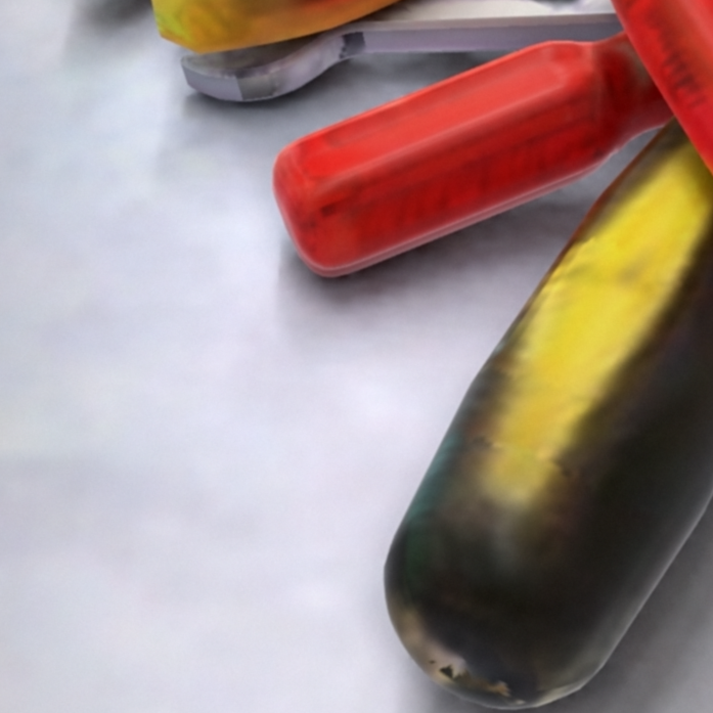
> Next: the small red screwdriver at x=526, y=115 or the surface at x=431, y=603, which is closer to the camera?
The surface at x=431, y=603
> Next: the surface at x=476, y=569 or the surface at x=470, y=374, which is closer to the camera?
The surface at x=476, y=569
> Next: the surface at x=542, y=566 or the surface at x=431, y=343, which is closer to the camera?
The surface at x=542, y=566
> distance from the surface at x=310, y=433 to the small red screwdriver at x=526, y=115?
0.054 m
